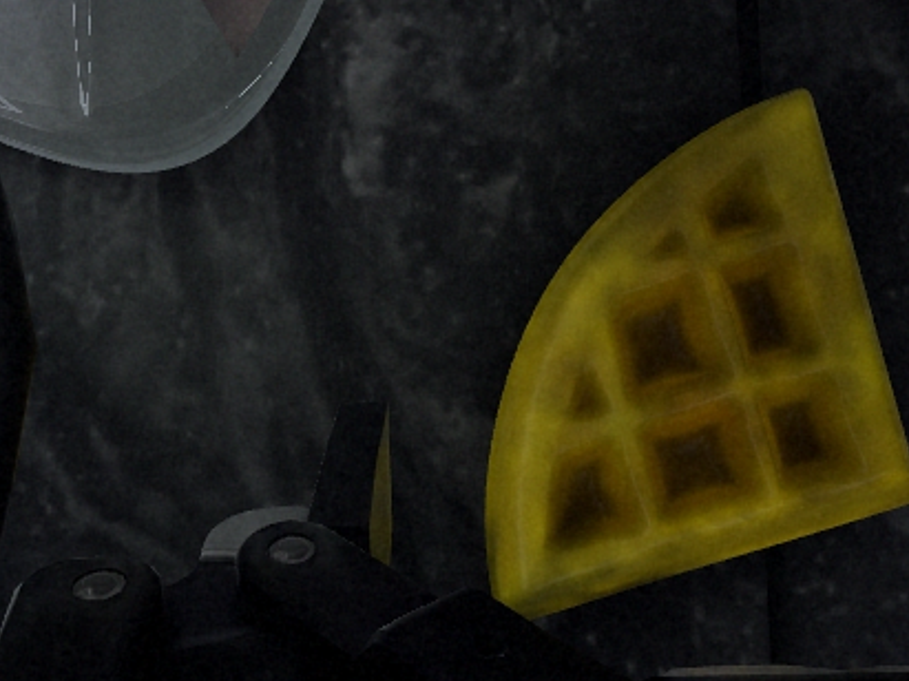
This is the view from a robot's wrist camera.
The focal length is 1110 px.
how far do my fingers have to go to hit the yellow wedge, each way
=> right 0.8 cm, down 1.7 cm and forward 2.7 cm
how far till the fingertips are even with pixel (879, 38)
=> 9.1 cm
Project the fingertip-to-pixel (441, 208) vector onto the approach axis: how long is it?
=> 7.6 cm
